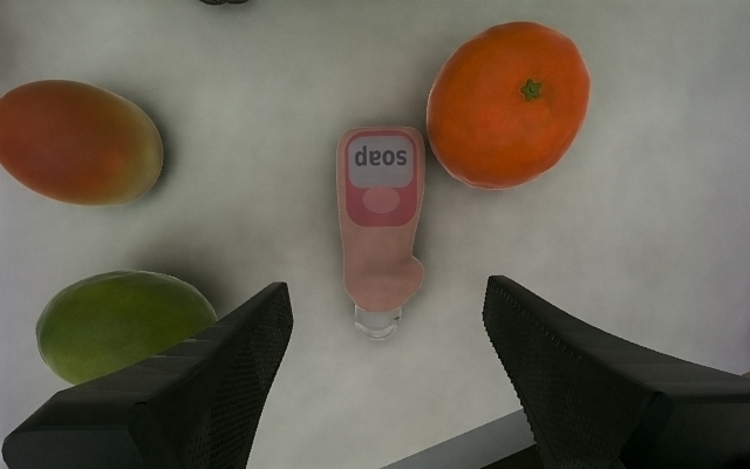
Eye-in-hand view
Q1. Does the orange fruit near (515, 73) lie closer than 1.8 in to the tips of the claw?
a. Yes
b. No
A1. b. No

Q2. Need to know: does aligning with pixel (526, 65) require a leftward move of the jaws?
a. Yes
b. No
A2. b. No

Q3. how far in front of the tool tip is pixel (290, 170), along the approach
a. 11.3 in
b. 20.8 in
c. 6.2 in
d. 3.4 in
A3. d. 3.4 in

Q4. Depth estimate for the pink bottle near (383, 226), please.
a. 6.0 in
b. 53.3 in
c. 25.8 in
d. 12.5 in
A4. a. 6.0 in

Q5. Operator question: how far should I jog the arm left/right and up/down to center on the pink bottle near (383, 226)?
A5. left by 0.0 in, up by 0.5 in

Q6. Estimate the distance between the camera and pixel (508, 20).
a. 14.1 in
b. 6.8 in
A6. b. 6.8 in

Q7. Lateral offset direction of pixel (508, 20) relative to the TCP: left or right?
a. left
b. right
A7. b. right

Q8. Sideways, where's pixel (290, 170) compared to the fingertips?
a. right by 2.4 in
b. left by 2.4 in
A8. b. left by 2.4 in

